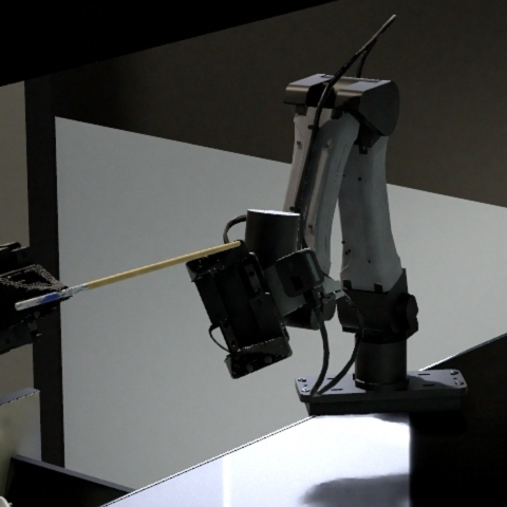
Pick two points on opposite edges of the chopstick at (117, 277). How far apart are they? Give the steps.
Physical size ≈ 24.1 cm
Opposite edges: (15, 307), (239, 242)
Size in pixels = √((239 - 15)² + (307 - 242)²) = 233 px
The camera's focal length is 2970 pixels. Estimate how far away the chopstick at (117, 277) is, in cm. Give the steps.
Distance = focal length · physical size / size in pixels = 2970 · 24.1 / 233 = 307.2 cm
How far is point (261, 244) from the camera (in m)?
3.157
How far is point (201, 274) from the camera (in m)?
3.013
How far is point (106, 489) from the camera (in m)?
3.618
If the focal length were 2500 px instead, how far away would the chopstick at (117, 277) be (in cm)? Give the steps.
Distance = focal length · physical size / size in pixels = 2500 · 24.1 / 233 = 258.6 cm
